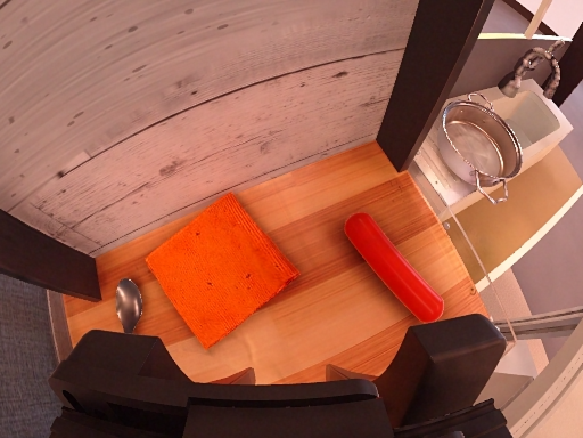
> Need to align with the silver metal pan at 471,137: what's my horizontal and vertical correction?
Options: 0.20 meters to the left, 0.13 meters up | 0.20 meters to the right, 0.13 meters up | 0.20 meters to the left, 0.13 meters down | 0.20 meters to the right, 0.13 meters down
0.20 meters to the right, 0.13 meters up
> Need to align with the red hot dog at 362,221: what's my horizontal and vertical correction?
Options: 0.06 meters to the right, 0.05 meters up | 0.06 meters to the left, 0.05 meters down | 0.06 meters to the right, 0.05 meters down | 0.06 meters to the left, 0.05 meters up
0.06 meters to the right, 0.05 meters up
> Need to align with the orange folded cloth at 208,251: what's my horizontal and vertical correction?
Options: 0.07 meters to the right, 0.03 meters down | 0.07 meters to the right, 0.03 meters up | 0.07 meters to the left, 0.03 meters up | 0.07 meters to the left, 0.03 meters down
0.07 meters to the left, 0.03 meters up
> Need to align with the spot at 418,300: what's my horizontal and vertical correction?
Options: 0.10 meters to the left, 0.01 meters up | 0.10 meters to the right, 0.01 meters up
0.10 meters to the right, 0.01 meters up
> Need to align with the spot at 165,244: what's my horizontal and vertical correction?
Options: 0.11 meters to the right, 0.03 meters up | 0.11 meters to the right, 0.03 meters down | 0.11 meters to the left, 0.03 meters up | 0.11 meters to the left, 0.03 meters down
0.11 meters to the left, 0.03 meters up
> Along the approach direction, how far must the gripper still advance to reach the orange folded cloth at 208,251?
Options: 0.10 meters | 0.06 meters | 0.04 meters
0.10 meters
